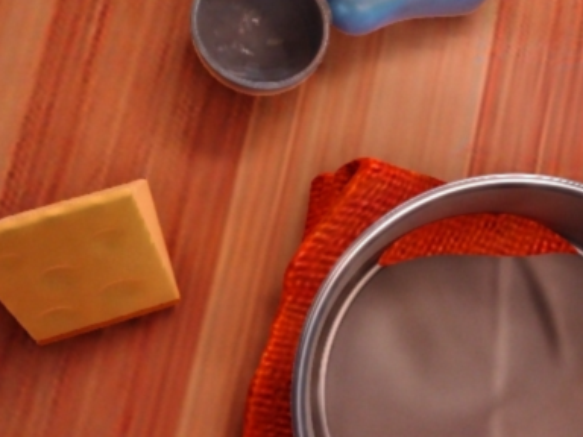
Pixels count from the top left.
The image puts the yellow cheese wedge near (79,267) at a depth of 19.5 centimetres.
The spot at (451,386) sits 21.6 centimetres from the camera.
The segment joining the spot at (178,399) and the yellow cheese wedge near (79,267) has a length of 4.9 centimetres.
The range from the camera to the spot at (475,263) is 22.0 centimetres.
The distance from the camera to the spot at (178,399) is 22.3 centimetres.
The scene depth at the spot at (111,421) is 22.1 centimetres.
